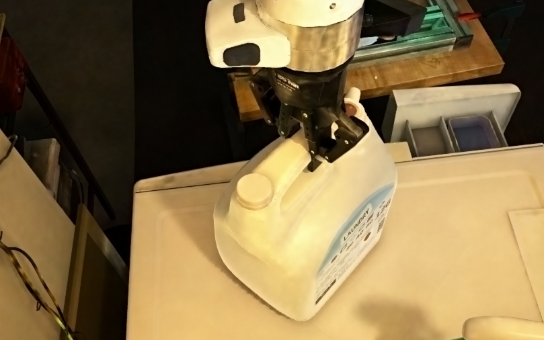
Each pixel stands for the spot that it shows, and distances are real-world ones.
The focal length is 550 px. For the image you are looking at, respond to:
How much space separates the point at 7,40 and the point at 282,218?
3.334ft

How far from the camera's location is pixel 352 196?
646mm

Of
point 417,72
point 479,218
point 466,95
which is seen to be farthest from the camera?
point 417,72

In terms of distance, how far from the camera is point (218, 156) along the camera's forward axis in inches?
87.03

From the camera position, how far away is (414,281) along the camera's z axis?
30.91 inches

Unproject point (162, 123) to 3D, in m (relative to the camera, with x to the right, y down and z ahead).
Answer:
(-0.467, -0.196, 2.326)

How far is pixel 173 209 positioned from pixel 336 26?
1.745 feet

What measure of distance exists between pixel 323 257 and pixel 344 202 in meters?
0.069

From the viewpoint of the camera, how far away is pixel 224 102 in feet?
7.264

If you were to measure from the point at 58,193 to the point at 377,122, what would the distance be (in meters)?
1.152

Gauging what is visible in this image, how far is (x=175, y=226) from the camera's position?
86.0 centimetres

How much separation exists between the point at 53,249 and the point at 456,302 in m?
0.596

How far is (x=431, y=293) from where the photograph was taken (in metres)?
0.773

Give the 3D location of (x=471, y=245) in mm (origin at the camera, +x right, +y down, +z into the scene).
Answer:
(294, 112, 811)

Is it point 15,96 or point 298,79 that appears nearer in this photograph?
point 298,79

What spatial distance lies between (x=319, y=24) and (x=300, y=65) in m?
0.044

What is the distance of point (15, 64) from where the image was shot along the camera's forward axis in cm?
130.4

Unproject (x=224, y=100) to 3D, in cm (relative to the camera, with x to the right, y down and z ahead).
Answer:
(-19.4, -28.1, 222.0)

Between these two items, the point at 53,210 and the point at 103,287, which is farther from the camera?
the point at 103,287

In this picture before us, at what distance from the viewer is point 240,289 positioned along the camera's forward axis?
2.604 feet

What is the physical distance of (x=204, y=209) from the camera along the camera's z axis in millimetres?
875

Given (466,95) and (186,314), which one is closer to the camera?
(186,314)

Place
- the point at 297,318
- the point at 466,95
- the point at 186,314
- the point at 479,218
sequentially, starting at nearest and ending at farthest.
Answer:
the point at 297,318 → the point at 186,314 → the point at 479,218 → the point at 466,95
